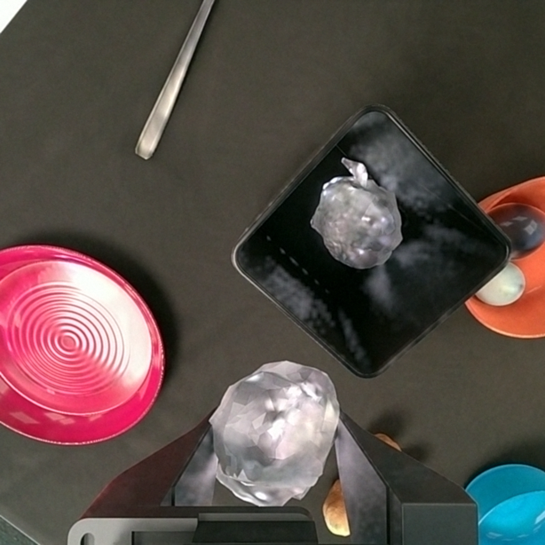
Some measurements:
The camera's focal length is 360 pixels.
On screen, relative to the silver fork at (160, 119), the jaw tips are lower.
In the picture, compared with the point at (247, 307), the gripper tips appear lower.
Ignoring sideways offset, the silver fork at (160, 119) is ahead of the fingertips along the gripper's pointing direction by 0.092m.
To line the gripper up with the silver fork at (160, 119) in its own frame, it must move 0.191m up.
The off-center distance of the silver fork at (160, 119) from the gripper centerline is 0.088m to the left.
